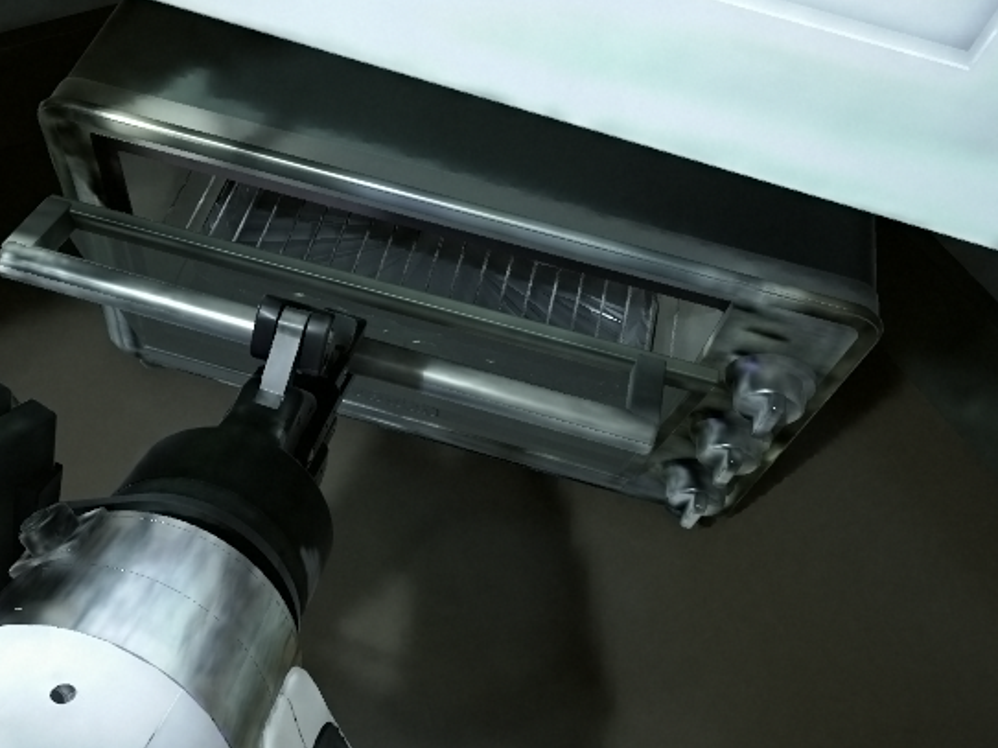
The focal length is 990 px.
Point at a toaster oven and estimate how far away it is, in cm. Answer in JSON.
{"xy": [706, 369], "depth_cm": 46.5}
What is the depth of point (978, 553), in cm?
70.7
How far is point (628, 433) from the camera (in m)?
0.439
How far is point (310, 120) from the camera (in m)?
0.514
